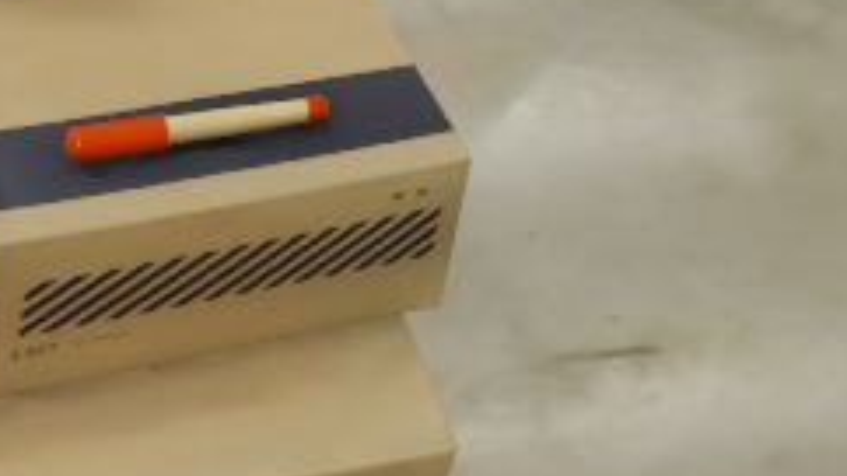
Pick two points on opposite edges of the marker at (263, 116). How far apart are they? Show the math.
True size ≈ 8.2 cm
Endpoints: (168, 130), (328, 107)
Size in pixels = √((328 − 168)² + (130 − 107)²) = 162 px
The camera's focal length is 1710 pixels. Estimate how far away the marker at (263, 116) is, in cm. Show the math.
Distance = focal length × true size / size in pixels = 1710 × 8.2 / 162 = 86.6 cm
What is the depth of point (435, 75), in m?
2.004
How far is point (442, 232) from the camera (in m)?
0.868
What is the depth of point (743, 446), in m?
1.654
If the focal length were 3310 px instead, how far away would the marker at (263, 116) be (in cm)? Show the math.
Distance = focal length × true size / size in pixels = 3310 × 8.2 / 162 = 167.5 cm
